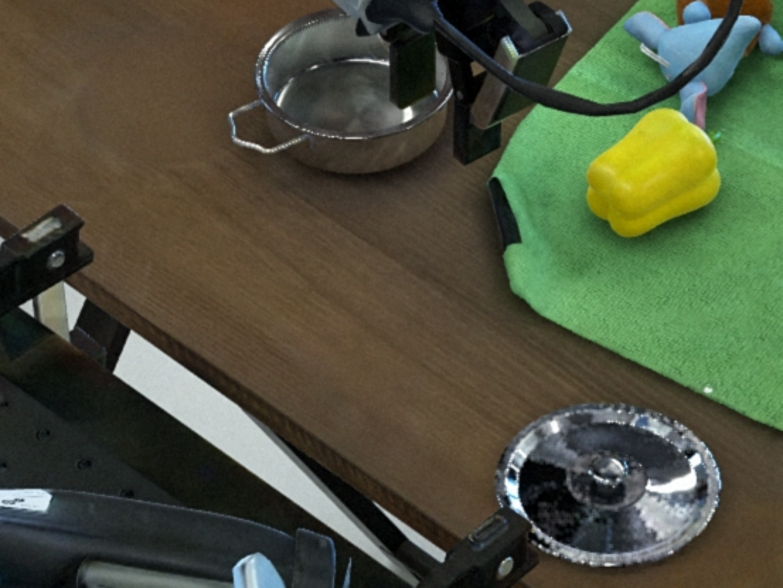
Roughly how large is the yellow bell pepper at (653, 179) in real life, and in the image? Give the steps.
Real size ≈ 6.1 cm
Endpoints: (607, 219), (706, 134)
Apparent size = √((706 - 607)² + (219 - 134)²) = 130 px
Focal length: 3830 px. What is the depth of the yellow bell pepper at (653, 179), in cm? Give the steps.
Distance from the camera = focal length · real size / apparent size = 3830 · 6.1 / 130 = 179.7 cm
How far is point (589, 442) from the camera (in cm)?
170.7
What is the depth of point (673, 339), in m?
1.75
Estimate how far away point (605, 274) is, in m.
1.79
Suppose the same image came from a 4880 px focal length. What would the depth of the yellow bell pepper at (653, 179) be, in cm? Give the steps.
Distance from the camera = focal length · real size / apparent size = 4880 · 6.1 / 130 = 229.0 cm
